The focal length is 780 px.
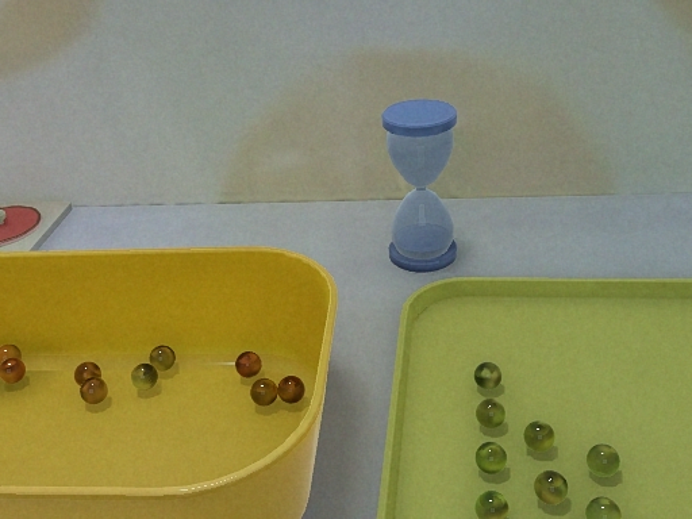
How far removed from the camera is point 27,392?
15.40 inches

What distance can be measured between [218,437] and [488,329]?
14.9 cm

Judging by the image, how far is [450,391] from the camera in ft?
1.207

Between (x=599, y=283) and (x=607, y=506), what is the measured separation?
0.158 meters

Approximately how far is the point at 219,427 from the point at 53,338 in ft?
0.367

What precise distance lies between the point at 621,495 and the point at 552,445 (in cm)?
3.2

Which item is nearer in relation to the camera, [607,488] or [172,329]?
[607,488]

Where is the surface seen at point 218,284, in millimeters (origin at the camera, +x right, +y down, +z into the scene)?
(-63, 12, 386)

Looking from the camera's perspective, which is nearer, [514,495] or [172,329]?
[514,495]

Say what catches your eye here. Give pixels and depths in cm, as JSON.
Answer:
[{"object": "blue sand timer", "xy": [430, 126], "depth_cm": 41.5}, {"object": "green marble", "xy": [545, 438], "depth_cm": 32.2}, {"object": "wooden shape puzzle board", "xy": [50, 208], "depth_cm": 56.2}]

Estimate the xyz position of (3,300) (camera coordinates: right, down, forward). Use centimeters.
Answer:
(-17.6, 2.1, 40.1)

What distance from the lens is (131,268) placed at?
1.269 ft

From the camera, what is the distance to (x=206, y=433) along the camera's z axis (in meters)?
0.357

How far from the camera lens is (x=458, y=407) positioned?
35.8 centimetres

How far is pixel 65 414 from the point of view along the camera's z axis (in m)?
0.375

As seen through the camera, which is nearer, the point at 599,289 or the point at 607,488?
the point at 607,488

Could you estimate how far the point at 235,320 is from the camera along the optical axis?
1.289 ft

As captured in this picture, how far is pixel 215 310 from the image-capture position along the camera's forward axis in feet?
1.284
